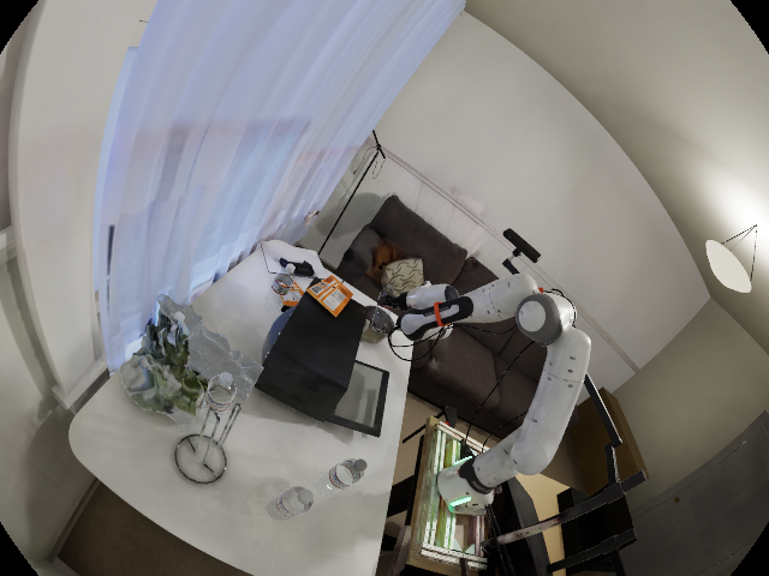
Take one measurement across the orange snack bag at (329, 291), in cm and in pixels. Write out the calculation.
Physical span ≈ 10.8 cm
Edge pixels: (318, 282), (345, 305)
Apparent span = √((345 - 318)² + (305 - 282)²) = 35 px
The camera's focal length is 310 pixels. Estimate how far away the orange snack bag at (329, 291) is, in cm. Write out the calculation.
Distance = focal length · physical span / apparent span = 310 · 10.8 / 35 = 95.7 cm
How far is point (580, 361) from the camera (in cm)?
58.4
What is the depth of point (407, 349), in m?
1.33
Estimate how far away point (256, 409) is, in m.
0.73
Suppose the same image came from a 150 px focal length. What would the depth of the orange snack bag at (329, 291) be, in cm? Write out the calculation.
Distance = focal length · physical span / apparent span = 150 · 10.8 / 35 = 46.3 cm
